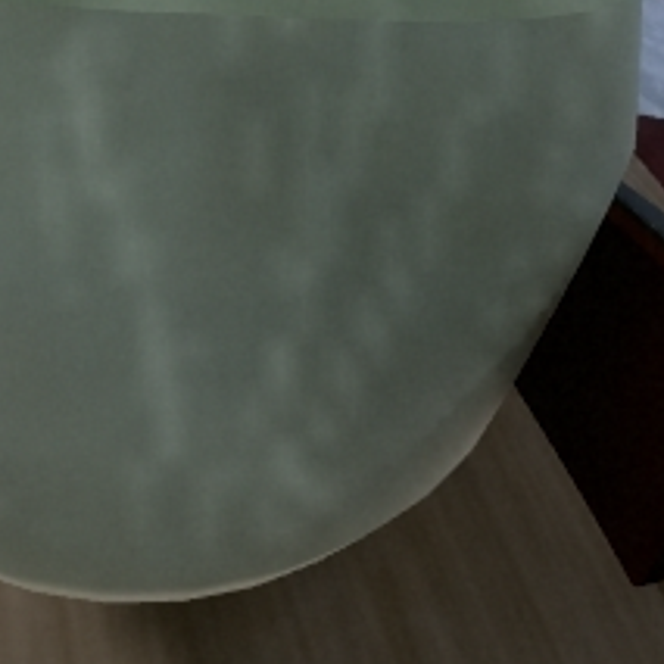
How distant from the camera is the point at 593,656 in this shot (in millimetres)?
145

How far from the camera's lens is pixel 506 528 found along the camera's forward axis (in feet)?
0.534

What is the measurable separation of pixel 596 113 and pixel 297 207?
26 millimetres

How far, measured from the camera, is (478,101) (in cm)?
4.1

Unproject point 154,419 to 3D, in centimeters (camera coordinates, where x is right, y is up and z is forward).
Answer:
(-1.1, -0.6, 4.6)

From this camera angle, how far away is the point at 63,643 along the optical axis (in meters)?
0.124

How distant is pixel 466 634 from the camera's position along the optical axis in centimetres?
14.4

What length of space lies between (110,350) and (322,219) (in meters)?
0.014

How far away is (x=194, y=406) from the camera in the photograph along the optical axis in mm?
46

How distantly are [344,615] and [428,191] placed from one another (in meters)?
0.118

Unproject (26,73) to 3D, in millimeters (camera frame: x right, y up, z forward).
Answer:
(-14, 12, 31)

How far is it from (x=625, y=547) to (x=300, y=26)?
0.168ft

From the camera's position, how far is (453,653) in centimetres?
14.0

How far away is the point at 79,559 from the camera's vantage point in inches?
2.35
